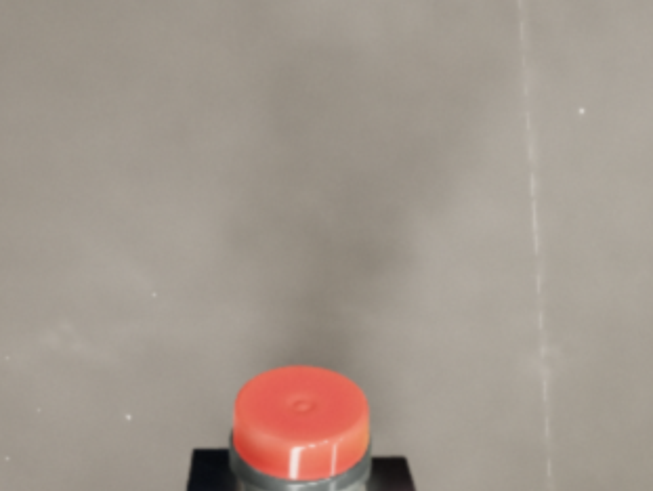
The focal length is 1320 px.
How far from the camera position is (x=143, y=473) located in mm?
222

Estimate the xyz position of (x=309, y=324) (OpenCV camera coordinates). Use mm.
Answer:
(-3, 13, 214)

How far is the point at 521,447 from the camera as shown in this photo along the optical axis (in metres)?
0.23

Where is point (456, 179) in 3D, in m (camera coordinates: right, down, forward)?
(0.020, -0.010, 0.206)

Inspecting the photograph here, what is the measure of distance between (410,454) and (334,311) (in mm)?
29

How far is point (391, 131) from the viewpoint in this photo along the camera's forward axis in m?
0.20

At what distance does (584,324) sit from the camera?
21.7 centimetres

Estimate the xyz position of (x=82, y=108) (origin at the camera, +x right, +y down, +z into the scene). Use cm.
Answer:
(-3.7, -2.1, 19.8)

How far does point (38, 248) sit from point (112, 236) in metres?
0.01

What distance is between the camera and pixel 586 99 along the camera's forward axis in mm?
202

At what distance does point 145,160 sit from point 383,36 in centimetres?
4.1

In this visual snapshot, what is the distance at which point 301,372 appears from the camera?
170 mm

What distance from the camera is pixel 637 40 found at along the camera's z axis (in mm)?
199

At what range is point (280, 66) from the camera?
0.20 metres

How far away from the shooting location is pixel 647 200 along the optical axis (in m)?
0.21
